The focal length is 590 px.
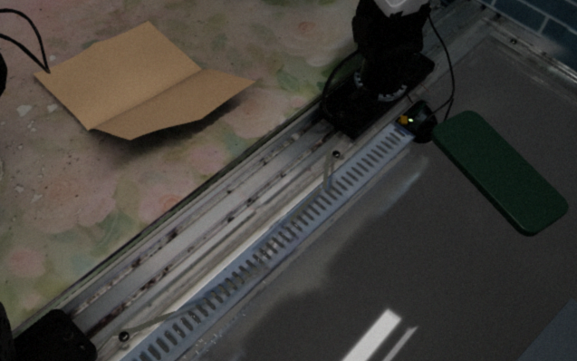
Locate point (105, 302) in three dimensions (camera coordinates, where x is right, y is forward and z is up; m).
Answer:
(-0.199, 0.655, -0.132)

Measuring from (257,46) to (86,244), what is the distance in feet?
1.300

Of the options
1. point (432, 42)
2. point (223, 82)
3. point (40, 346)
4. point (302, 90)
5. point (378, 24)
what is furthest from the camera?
point (432, 42)

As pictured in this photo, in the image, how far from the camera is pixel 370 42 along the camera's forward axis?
0.756 meters

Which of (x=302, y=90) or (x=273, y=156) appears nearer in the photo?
(x=273, y=156)

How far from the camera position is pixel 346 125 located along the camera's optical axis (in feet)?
2.622

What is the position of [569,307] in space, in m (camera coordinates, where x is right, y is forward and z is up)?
(0.333, 0.697, -0.150)

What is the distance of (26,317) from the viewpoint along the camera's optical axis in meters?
0.637

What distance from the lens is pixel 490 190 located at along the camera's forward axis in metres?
0.777

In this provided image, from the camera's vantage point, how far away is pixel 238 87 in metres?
0.774

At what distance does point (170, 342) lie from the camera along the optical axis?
63.2 cm

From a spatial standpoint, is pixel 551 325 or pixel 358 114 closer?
pixel 551 325

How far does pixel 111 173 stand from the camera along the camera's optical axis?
74.9cm

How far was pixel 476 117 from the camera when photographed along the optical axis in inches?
33.44

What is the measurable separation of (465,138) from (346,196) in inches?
7.82

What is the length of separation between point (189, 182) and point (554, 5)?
0.642 m

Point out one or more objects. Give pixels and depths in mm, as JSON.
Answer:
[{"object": "green rectangular slab", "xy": [465, 131], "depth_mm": 831}, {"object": "brown folded paper", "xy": [120, 102], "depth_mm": 808}]

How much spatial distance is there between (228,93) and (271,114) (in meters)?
0.085
